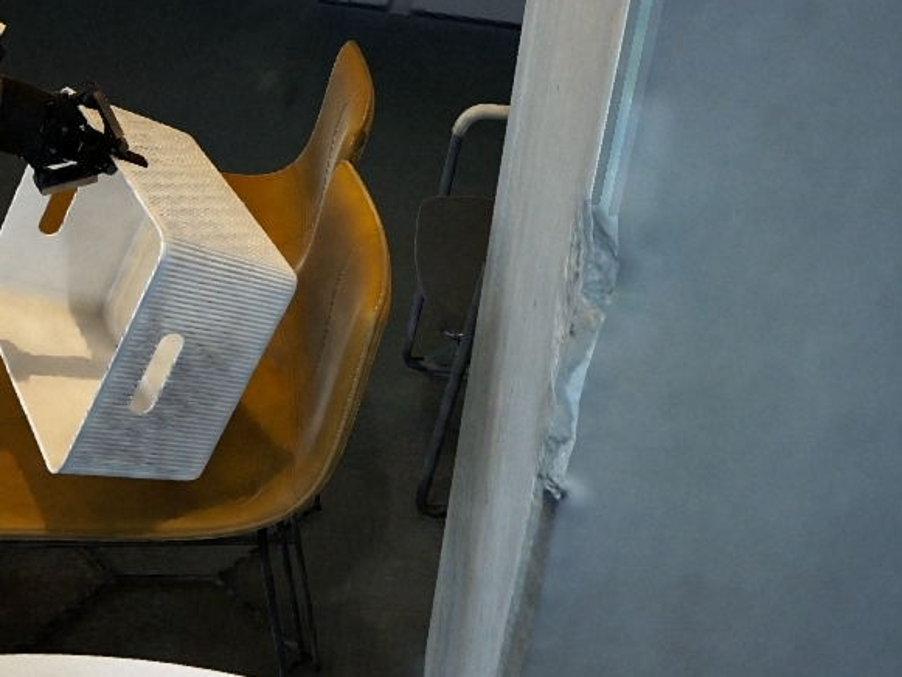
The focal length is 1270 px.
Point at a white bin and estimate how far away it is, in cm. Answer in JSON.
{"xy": [90, 311], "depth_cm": 162.0}
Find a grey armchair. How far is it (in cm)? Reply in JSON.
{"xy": [455, 294], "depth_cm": 237.8}
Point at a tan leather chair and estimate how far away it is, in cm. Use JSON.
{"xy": [340, 320], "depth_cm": 143.3}
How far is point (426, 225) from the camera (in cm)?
259.4
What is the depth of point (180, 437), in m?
1.350
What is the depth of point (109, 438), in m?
1.295
